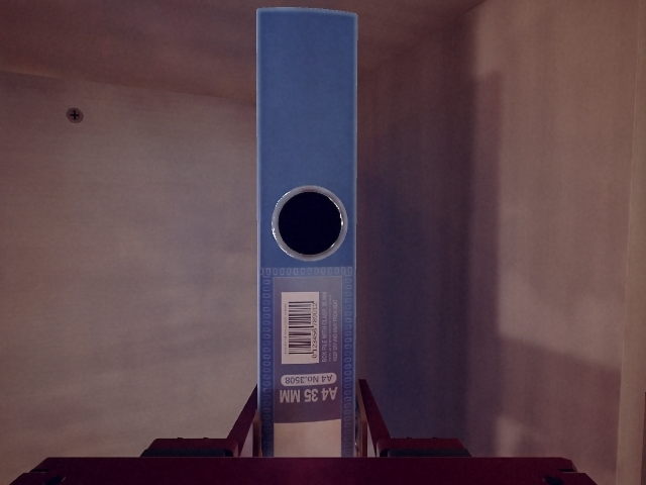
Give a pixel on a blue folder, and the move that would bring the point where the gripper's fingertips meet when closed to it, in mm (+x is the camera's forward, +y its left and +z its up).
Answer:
(310, 361), offset (-34, 0, 30)

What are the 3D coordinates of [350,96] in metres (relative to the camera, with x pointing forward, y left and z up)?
(0.159, -0.011, 0.055)

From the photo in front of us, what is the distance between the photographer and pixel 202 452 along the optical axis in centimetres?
11.9

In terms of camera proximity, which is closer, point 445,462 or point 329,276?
point 445,462

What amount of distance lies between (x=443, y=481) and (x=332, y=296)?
0.242 ft

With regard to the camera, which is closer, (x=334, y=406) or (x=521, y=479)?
(x=521, y=479)

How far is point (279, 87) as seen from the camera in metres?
0.155

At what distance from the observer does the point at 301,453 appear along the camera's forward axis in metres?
0.160

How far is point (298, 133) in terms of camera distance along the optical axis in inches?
6.14

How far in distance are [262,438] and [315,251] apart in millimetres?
74

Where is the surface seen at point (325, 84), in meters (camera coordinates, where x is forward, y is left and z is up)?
(0.157, -0.001, 0.059)

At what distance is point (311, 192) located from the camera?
0.514 ft

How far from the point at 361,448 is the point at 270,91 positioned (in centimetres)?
13.6

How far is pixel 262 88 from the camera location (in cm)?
15.5

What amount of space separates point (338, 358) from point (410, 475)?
61mm

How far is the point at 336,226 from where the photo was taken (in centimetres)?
15.9

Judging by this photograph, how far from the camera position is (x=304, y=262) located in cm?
15.8
